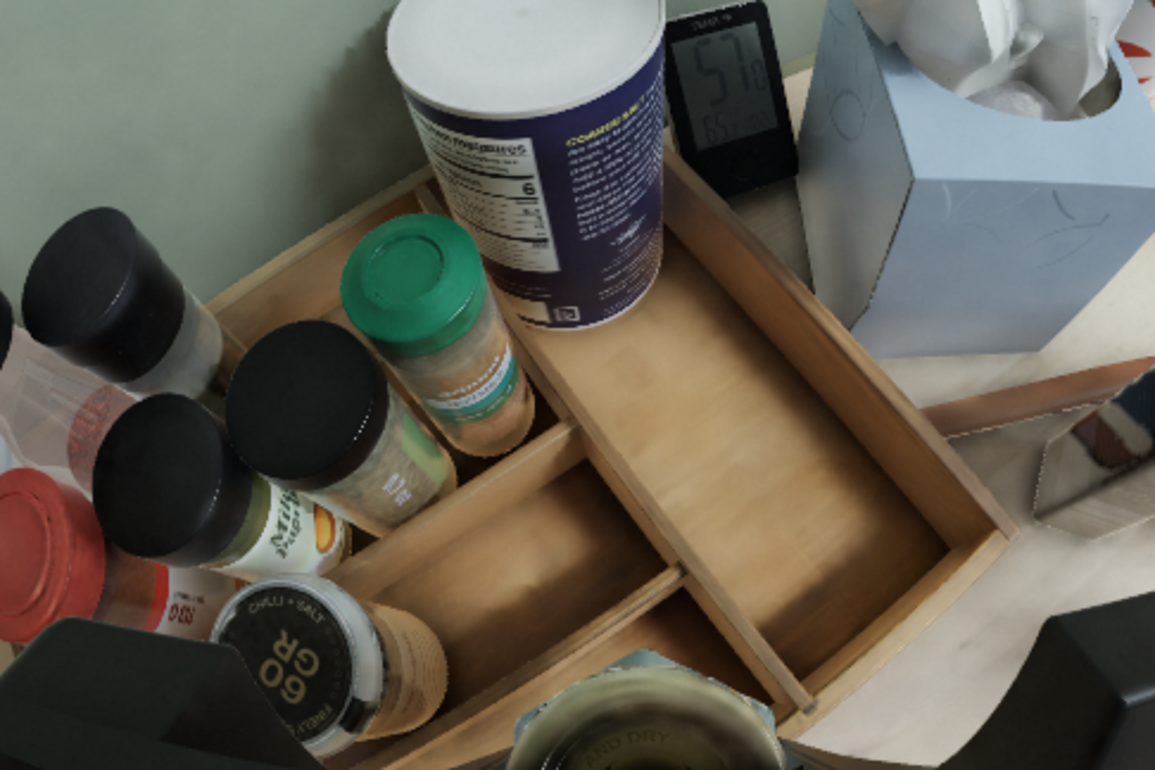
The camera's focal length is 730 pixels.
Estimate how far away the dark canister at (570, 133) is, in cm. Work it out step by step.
Physical span ≈ 8.0 cm
Edge pixels: (418, 133), (662, 133)
Apparent span = 662 - 418 = 244 px
Distance = focal length × physical span / apparent span = 730 × 8.0 / 244 = 23.9 cm
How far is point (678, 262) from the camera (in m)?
0.331
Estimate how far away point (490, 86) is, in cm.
19.7
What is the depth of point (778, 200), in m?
0.355
